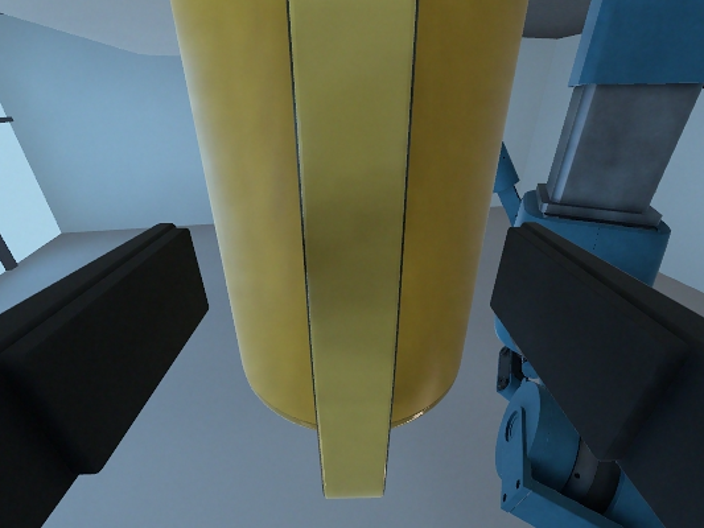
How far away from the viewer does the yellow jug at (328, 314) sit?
6.6 cm

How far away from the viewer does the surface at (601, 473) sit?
23.5 cm

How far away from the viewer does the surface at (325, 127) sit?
5.2 cm

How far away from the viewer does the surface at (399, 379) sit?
14.4 cm

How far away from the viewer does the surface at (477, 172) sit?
11.6 cm

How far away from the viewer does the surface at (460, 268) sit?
13.3 cm

